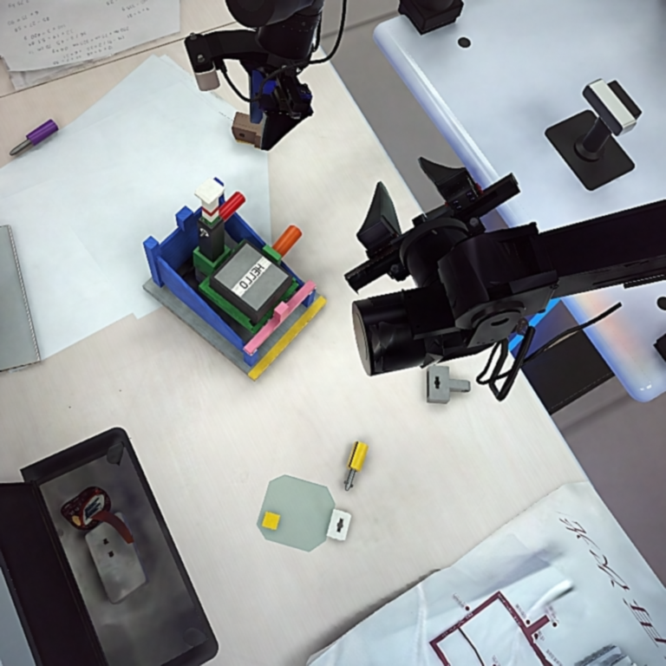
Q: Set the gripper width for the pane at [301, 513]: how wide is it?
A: 3.8 inches.
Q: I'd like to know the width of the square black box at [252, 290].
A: 2.9 inches.
